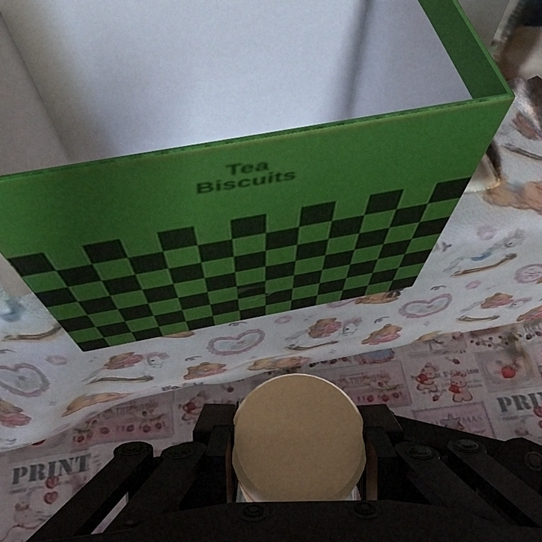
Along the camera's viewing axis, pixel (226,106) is 31.1 centimeters out.
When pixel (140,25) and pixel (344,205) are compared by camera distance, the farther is pixel (140,25).
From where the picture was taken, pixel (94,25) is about 25.0 centimeters away.
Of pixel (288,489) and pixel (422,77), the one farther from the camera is pixel (422,77).
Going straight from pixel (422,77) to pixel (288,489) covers 18.6 centimeters.
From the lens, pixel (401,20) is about 24.0 centimeters away.
